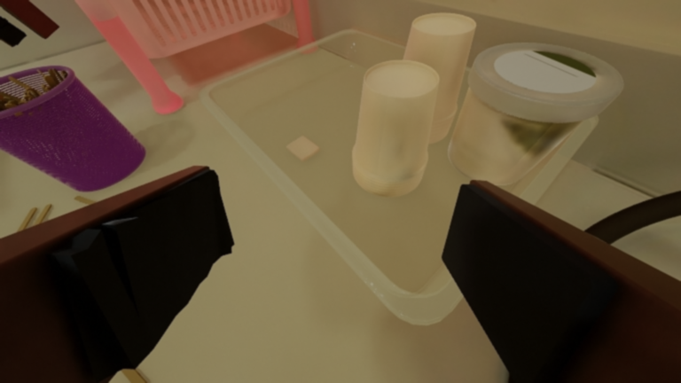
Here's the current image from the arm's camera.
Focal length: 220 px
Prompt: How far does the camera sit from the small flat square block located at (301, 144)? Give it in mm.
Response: ~258 mm

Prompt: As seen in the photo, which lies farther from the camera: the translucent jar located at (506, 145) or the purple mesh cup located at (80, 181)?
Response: The purple mesh cup

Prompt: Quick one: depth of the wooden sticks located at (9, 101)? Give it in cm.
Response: ~17.1 cm

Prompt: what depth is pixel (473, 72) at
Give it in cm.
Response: ~17.0 cm

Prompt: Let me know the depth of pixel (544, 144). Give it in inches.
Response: ~6.5 in

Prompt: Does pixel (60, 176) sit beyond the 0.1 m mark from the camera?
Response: Yes

